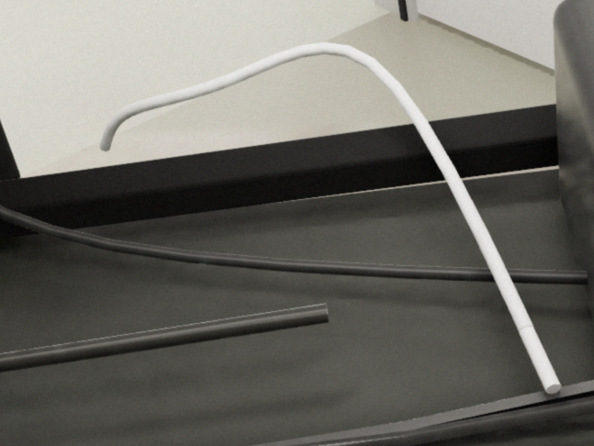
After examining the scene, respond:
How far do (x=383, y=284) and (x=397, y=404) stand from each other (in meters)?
0.062

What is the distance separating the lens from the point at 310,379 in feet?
1.380

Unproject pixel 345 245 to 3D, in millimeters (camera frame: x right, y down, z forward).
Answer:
(19, 9, 480)

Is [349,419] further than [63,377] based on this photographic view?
No

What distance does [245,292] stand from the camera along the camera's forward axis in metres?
0.465

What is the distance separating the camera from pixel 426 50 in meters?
2.187

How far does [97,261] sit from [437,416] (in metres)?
0.172

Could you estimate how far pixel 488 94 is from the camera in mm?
2021

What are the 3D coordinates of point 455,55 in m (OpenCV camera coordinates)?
(0.274, -0.290, 2.151)

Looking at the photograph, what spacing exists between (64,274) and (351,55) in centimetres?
14.3

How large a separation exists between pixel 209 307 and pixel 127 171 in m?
0.075

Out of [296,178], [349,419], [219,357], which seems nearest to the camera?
[349,419]

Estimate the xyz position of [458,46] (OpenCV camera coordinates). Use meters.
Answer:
(0.283, -0.309, 2.177)

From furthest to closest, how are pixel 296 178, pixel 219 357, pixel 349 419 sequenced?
pixel 296 178 > pixel 219 357 > pixel 349 419

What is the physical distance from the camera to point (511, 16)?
2039mm

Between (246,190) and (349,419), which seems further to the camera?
(246,190)

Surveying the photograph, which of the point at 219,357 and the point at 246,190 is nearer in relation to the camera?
the point at 219,357

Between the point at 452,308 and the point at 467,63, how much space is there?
1722 millimetres

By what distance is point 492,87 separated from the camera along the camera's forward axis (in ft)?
6.688

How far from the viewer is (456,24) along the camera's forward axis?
2.182 meters

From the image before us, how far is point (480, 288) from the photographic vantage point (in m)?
0.447

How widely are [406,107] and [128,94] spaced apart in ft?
6.017

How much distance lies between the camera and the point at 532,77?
80.41 inches
